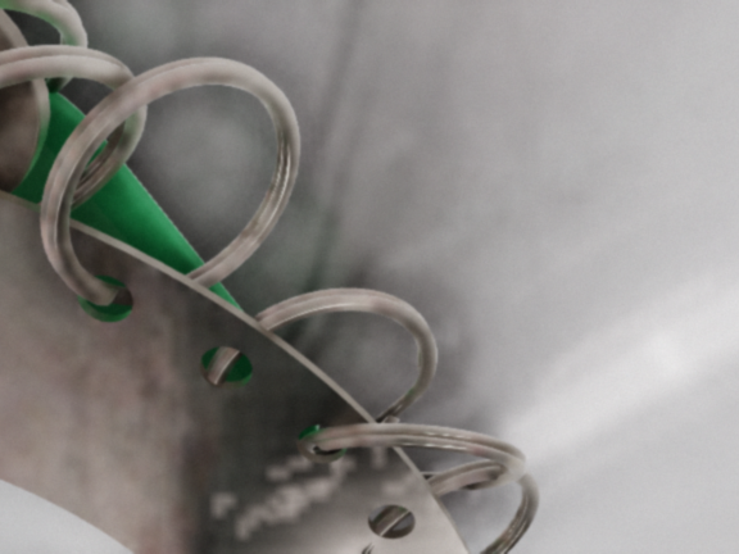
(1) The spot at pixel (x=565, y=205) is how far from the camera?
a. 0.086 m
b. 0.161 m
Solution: a
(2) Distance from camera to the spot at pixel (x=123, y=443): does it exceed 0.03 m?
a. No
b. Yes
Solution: b
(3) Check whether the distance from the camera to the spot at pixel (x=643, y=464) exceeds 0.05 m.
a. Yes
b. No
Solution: a
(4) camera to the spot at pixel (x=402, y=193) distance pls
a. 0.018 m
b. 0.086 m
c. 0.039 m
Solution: b
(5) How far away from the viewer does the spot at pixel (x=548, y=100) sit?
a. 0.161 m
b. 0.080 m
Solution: b
